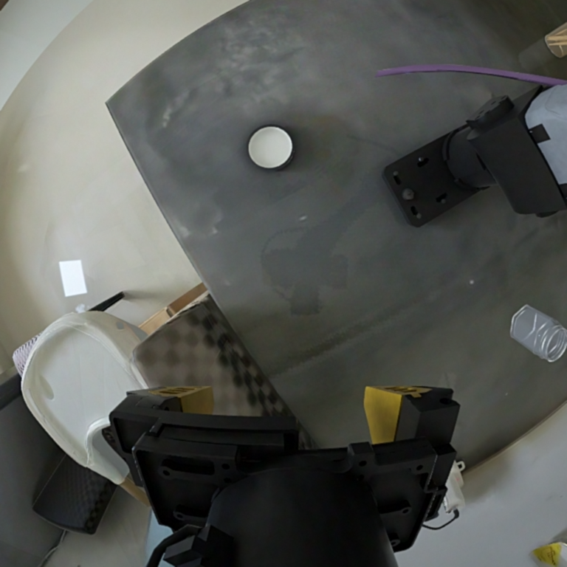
Which object has the greater depth, the jar lid seen at (271,153) or pixel (195,407)?
the jar lid seen at (271,153)

What's the depth to the empty clear jar seen at (543,329)?
around 23.4 centimeters

What depth would a depth sensor at the camera report for pixel (504,131)?
around 11.7 centimeters

